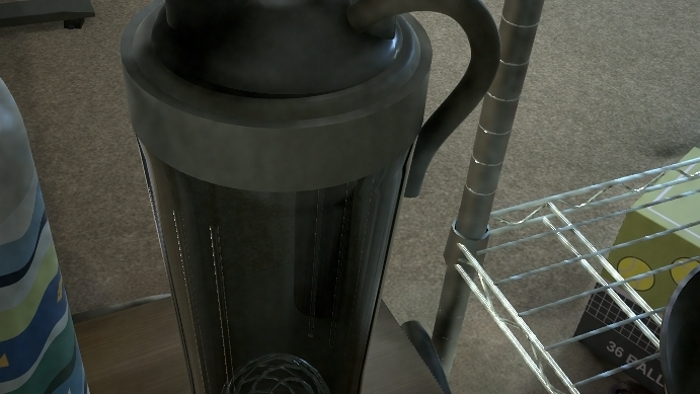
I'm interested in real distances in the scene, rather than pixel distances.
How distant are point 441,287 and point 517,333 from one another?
0.155 metres

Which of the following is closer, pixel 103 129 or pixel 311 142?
pixel 311 142

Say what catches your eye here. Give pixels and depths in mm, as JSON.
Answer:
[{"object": "dark gray shaker bottle", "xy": [308, 318], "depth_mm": 258}]

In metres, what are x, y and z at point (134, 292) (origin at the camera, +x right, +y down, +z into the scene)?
(-0.367, 0.162, 1.371)

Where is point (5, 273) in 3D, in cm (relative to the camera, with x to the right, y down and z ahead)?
(-10.0, 2.2, 23.4)

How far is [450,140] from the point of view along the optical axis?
1.757m

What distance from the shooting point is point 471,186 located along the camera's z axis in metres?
0.543

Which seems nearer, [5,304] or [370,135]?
[370,135]

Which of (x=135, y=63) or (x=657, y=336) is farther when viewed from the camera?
(x=657, y=336)

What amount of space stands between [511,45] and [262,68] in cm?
28.9

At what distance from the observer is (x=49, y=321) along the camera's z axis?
263mm

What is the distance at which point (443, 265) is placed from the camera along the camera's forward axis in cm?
146.8

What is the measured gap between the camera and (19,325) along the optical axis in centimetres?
24.8

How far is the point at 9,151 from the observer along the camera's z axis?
0.224 meters

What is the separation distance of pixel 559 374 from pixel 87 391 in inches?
11.48

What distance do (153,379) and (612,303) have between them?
39.70 inches

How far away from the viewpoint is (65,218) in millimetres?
1493

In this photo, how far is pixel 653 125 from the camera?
74.28 inches
